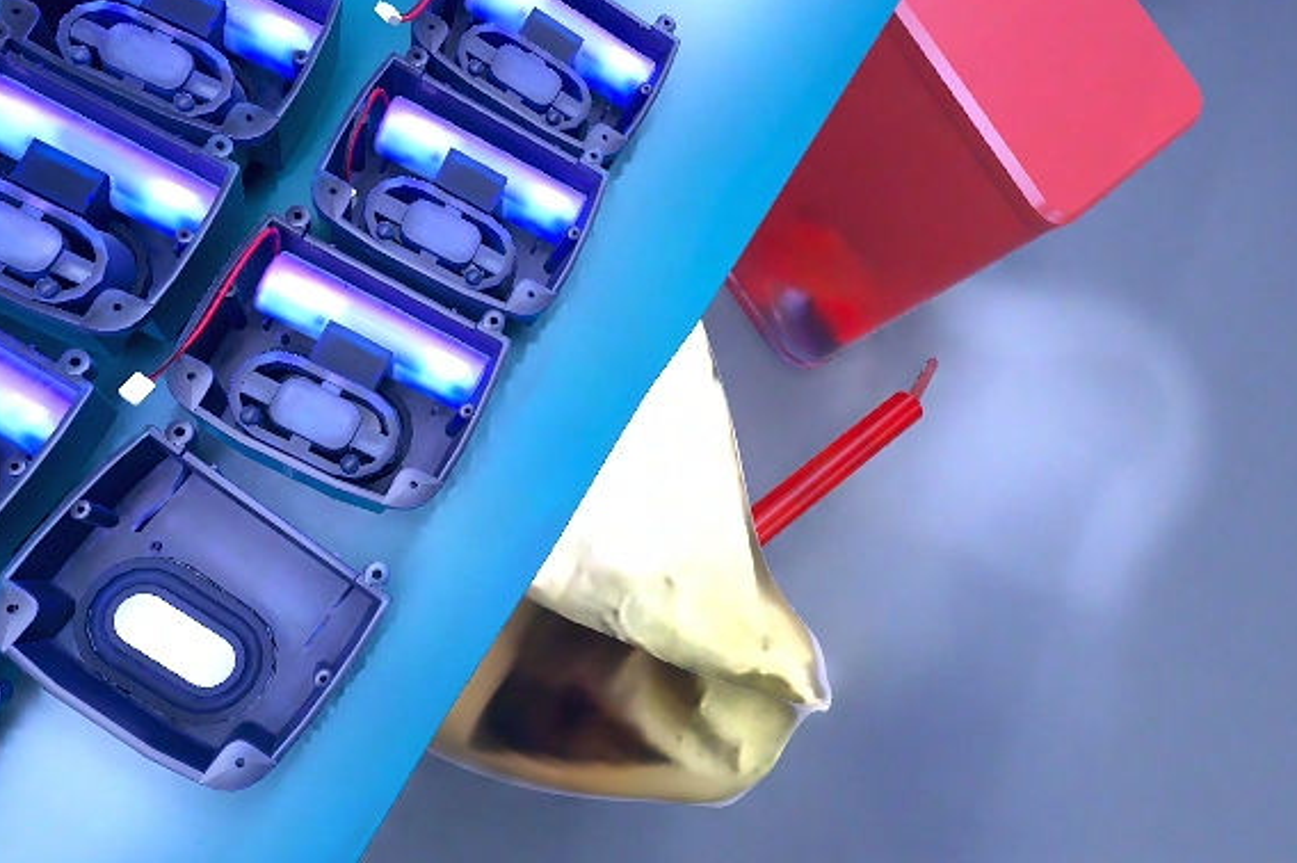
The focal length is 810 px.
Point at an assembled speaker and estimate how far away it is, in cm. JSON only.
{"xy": [473, 190], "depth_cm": 24.2}
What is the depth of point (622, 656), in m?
0.651
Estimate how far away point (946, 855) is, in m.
1.073
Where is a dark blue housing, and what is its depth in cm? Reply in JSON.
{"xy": [87, 535], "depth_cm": 21.3}
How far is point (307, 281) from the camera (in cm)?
22.4
